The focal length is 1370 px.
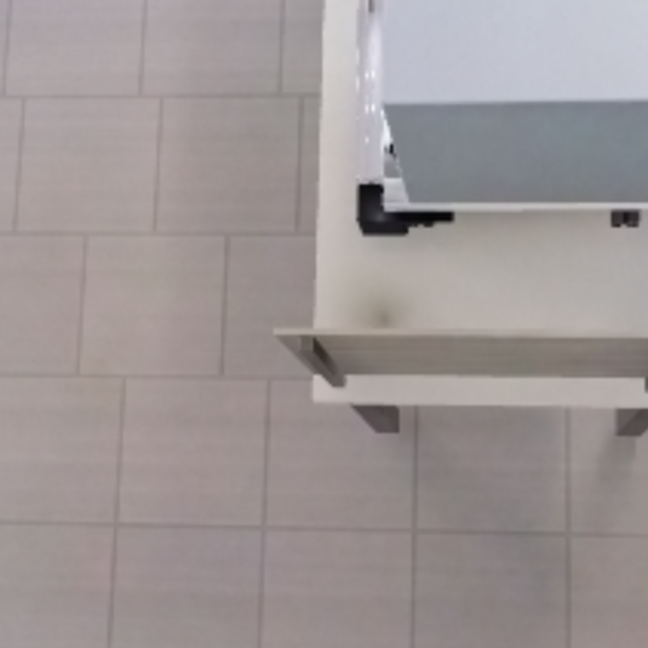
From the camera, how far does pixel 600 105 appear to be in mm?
1479

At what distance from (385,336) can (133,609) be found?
1.342 metres

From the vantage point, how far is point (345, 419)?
2790 mm

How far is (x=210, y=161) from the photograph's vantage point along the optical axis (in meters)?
2.920

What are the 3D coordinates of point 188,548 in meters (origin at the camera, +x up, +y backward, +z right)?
(-0.454, -2.786, -0.273)

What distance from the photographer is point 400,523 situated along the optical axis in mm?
2741

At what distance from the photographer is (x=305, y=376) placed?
110.85 inches

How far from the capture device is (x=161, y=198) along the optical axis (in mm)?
2919

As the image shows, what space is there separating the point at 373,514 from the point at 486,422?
0.295 meters

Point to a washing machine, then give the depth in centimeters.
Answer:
(449,87), 148.0 centimeters

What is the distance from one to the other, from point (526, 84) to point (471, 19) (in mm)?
96

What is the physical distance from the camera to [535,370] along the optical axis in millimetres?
1904

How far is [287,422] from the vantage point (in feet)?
9.200

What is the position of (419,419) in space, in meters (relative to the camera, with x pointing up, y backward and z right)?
(-0.193, -2.772, 0.194)

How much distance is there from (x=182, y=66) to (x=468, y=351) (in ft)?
4.715
